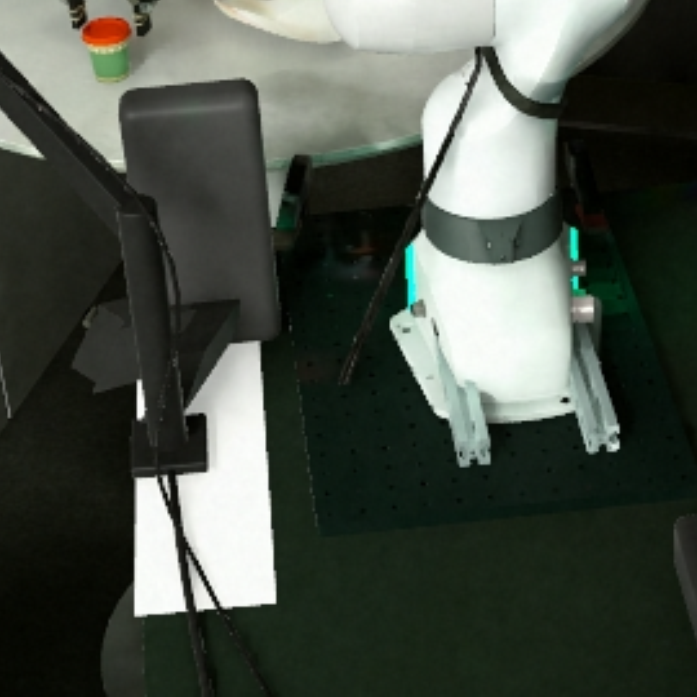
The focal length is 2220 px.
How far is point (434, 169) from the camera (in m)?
1.811
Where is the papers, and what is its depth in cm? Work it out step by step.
Position in the image: (246, 574)
Edges: (178, 478), (268, 472)
Apparent size = sqrt((268 - 178)^2 + (478 - 472)^2) = 90 px
Physical size: about 7.5 cm
Depth = focal length * physical size / apparent size = 2220 * 7.5 / 90 = 185.0 cm
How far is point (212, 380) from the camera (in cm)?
193.8
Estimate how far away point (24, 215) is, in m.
3.605
